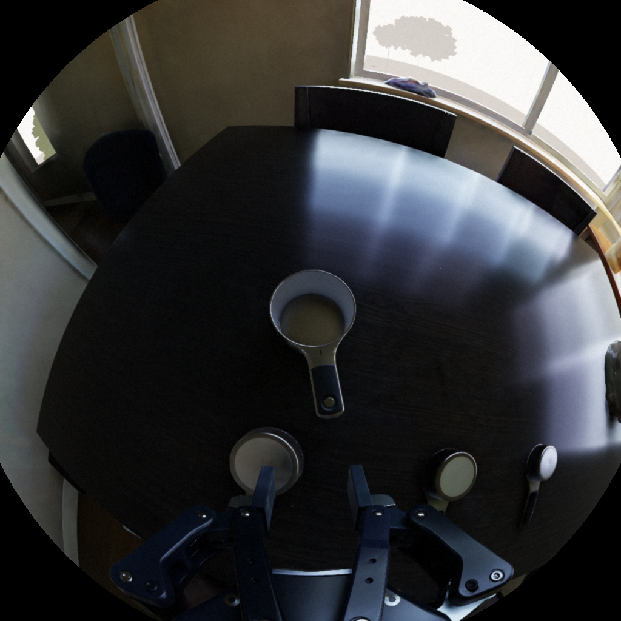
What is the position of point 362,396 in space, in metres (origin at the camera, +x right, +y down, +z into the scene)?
(0.056, 0.093, 0.242)

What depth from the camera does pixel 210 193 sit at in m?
0.39

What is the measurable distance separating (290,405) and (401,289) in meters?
0.20

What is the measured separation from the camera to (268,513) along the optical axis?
90 mm

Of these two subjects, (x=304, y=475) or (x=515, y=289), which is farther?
(x=515, y=289)

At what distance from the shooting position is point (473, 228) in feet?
1.19

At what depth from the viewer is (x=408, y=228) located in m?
0.35

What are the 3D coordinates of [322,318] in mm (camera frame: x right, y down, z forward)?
(15, 9, 279)

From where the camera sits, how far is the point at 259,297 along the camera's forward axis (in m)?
0.29

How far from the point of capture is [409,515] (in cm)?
6.9

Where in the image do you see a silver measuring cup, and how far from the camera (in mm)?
[443,478], 174 mm

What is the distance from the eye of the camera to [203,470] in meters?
0.20

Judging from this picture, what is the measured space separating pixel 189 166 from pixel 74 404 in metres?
0.54

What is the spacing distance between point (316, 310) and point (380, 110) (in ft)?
2.02

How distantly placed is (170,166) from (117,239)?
4.273 ft

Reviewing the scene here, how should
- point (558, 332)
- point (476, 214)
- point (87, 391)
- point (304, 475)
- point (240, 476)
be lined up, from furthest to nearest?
point (476, 214)
point (558, 332)
point (87, 391)
point (304, 475)
point (240, 476)

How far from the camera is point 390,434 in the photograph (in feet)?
0.73

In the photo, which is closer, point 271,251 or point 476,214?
point 271,251
